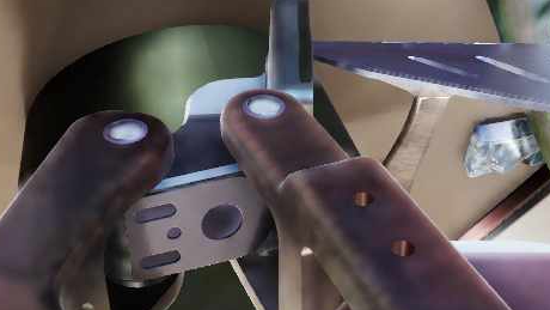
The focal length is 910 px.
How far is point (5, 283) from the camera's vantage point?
0.09 m

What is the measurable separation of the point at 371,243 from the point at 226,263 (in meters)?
0.28

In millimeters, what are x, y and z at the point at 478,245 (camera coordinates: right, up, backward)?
(23, -10, -104)

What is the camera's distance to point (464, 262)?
0.09m

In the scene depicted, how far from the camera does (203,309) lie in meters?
0.35

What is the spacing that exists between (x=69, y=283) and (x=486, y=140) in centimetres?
54.2

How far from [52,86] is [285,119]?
14.25 inches

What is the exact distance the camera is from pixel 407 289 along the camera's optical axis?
0.09 m

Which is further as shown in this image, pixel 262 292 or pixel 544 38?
pixel 544 38

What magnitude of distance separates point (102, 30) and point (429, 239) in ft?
1.22

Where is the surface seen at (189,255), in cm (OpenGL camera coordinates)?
(-1.2, -1.4, -12.5)

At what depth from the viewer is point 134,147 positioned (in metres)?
0.12

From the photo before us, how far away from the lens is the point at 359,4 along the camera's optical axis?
472 mm

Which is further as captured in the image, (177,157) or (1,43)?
(1,43)

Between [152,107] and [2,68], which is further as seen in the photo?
[2,68]

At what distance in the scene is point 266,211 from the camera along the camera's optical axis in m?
0.13

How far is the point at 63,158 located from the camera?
11.3 centimetres

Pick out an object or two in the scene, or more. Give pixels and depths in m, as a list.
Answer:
- small crumpled packet (489,140): 0.614 m
